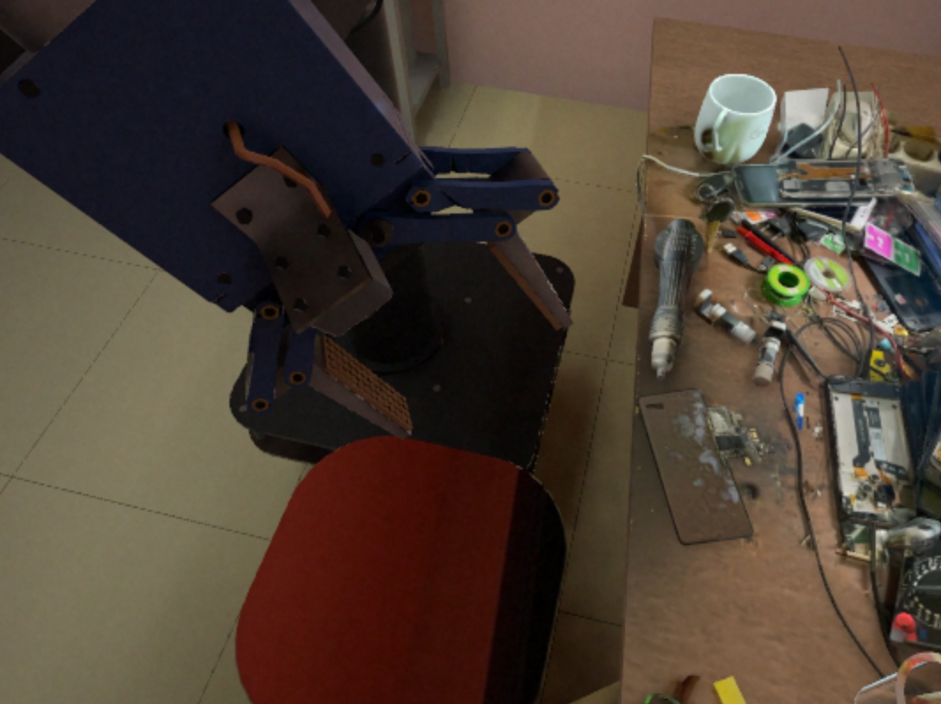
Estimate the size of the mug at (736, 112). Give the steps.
Real size ≈ 11.7 cm
Endpoints: (719, 163), (749, 76)
Apparent size = √((749 − 719)² + (163 − 76)²) = 92 px
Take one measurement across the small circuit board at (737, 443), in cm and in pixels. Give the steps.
Real size ≈ 6.6 cm
Endpoints: (723, 406), (745, 465)
Apparent size = √((745 − 723)² + (465 − 406)²) = 63 px
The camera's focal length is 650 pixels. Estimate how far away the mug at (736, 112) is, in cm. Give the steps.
Depth = focal length × real size ÷ apparent size = 650 × 11.7 ÷ 92 = 82.7 cm
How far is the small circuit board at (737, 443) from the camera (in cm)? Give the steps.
Depth = focal length × real size ÷ apparent size = 650 × 6.6 ÷ 63 = 68.1 cm
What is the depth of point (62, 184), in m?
0.173
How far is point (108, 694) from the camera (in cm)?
118.3
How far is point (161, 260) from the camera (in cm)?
19.4
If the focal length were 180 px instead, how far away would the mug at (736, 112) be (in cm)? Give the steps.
Depth = focal length × real size ÷ apparent size = 180 × 11.7 ÷ 92 = 22.9 cm
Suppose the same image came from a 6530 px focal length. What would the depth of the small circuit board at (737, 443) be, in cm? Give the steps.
Depth = focal length × real size ÷ apparent size = 6530 × 6.6 ÷ 63 = 684.1 cm
